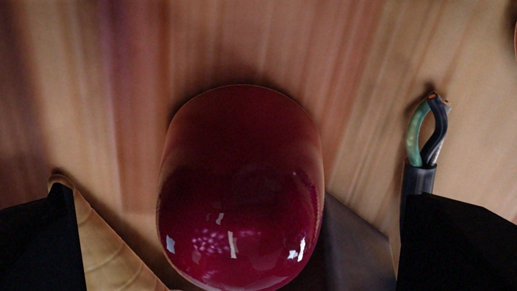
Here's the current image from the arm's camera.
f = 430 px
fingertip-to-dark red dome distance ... 10 millimeters
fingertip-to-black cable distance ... 56 millimeters
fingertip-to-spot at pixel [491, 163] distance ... 82 millimeters
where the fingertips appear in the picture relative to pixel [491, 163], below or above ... below
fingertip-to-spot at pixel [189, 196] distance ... 18 millimeters
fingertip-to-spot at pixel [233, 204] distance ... 12 millimeters
